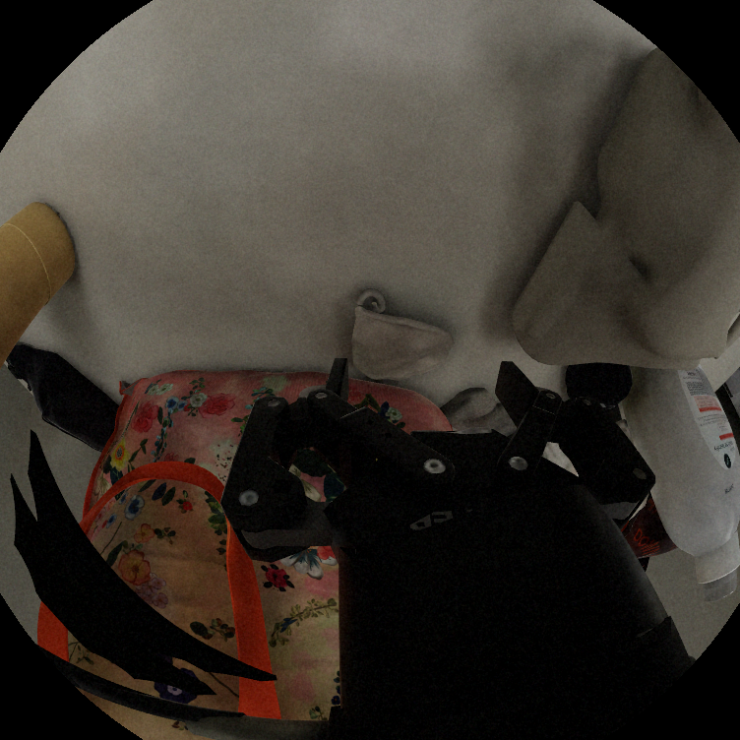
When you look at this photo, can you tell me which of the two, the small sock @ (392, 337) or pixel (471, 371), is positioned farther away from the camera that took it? Pixel (471, 371)
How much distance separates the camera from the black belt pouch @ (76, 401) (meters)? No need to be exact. Around 0.28 meters
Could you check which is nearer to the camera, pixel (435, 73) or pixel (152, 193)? Pixel (435, 73)
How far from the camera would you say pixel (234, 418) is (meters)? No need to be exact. Around 0.21 meters
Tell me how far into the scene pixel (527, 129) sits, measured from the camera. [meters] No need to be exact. Around 0.11 meters
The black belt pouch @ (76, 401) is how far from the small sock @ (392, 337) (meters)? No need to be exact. Around 0.46 meters
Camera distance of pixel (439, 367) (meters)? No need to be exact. Around 0.28 meters
